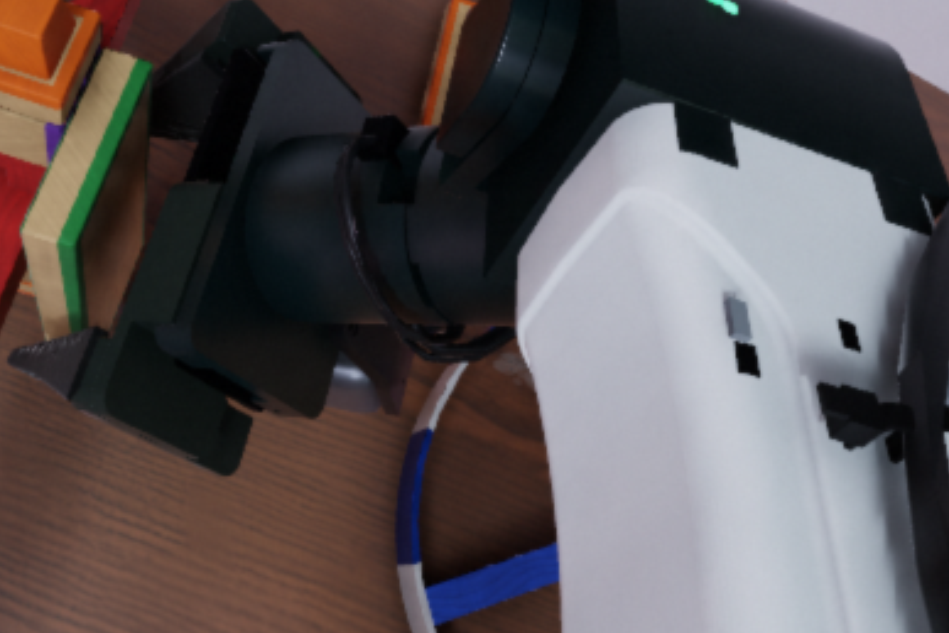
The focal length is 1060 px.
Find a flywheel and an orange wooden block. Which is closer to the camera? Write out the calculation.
Flywheel: pixel (467, 587), depth ≈ 47.3 cm
Orange wooden block: pixel (38, 55), depth ≈ 28.2 cm
Compare the depths: 28.2 < 47.3
Answer: orange wooden block
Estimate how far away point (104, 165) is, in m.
0.303
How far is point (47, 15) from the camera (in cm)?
28.0
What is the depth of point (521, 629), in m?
0.500
